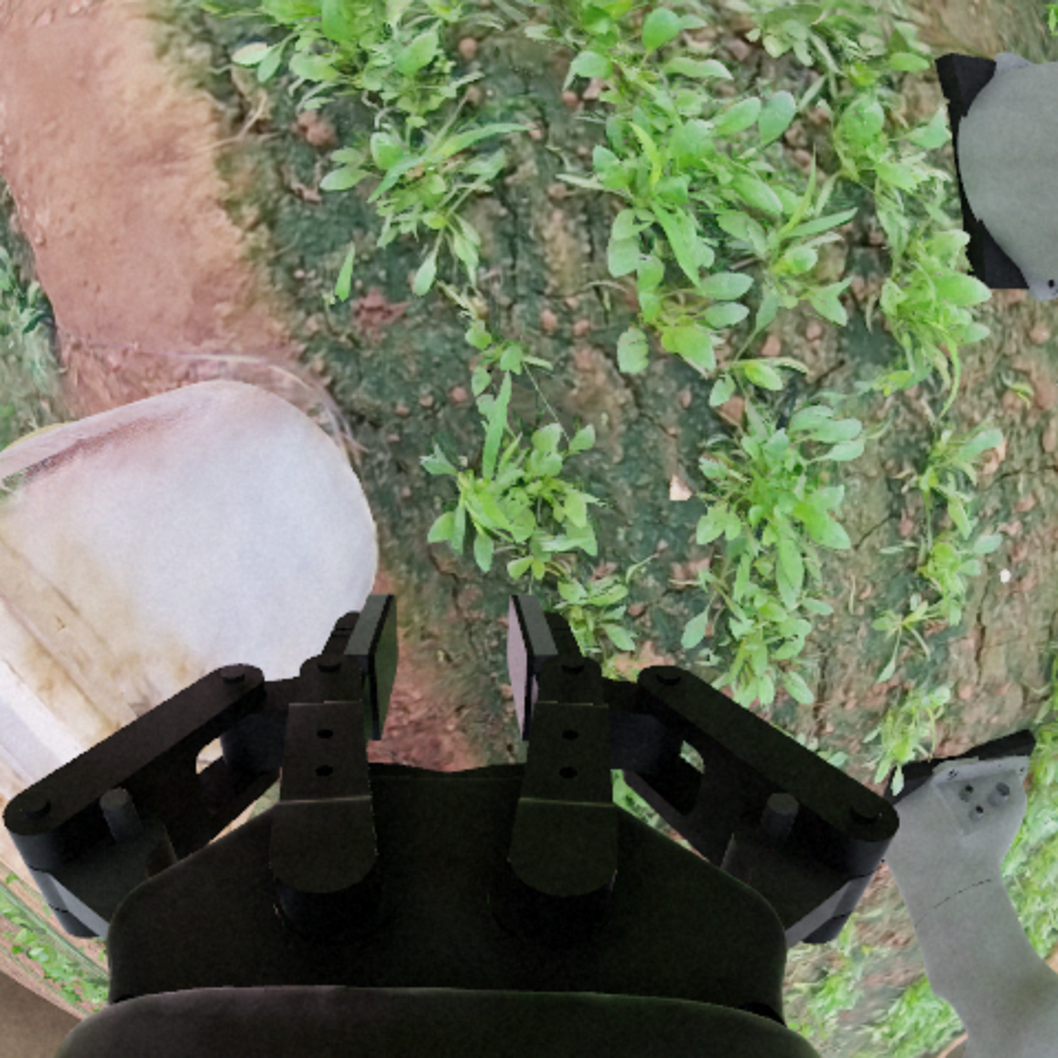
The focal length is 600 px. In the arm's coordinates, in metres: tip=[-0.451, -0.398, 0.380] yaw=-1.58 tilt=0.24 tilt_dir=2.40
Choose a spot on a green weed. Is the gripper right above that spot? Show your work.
Green weed: pixel (488, 466)
Spot straight below the gripper: (523, 389)
Error right in the image: about -0.014 m
Error up in the image: about -0.028 m
Image right, in the arm's axes = (cos(yaw), sin(yaw)) = (cos(-1.58), sin(-1.58)) = (-0.009, -1.000)
Image up, in the arm's axes = (-sin(yaw), cos(yaw)) = (1.000, -0.009)
Move = error right * image right + error up * image up = -0.014 * (-0.009, -1.000) + (-0.028) * (1.000, -0.009) = (-0.028, 0.014) m
Target = tip + move = (-0.451, -0.398) + (-0.028, 0.014) = (-0.479, -0.384) m
Length of the move = sqrt((-0.028)^2 + 0.014^2) = 0.031 m
Lined up (within 0.02 m)? 0.031 >= 0.02, so no
